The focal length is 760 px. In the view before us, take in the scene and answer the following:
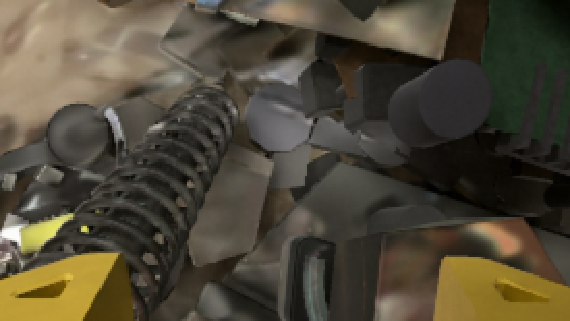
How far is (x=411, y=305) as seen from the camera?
0.217 metres

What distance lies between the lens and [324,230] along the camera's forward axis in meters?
0.313

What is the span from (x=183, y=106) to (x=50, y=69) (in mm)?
81

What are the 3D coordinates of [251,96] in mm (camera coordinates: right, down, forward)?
(-14, -27, 310)

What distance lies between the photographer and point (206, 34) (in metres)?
0.312

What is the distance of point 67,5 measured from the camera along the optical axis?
31.2 centimetres

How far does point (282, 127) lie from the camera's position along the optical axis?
31.1 centimetres

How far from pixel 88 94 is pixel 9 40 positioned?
1.54 inches

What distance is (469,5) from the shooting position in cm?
23.9

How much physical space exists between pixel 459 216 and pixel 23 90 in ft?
0.617

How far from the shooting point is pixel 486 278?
0.085 metres

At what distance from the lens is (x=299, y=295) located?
276 millimetres

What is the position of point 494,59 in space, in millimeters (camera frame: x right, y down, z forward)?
(62, -30, 223)

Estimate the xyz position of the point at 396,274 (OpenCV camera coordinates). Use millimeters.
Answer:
(31, 32, 217)

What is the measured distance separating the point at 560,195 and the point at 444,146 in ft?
0.172

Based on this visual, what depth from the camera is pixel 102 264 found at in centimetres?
8.7
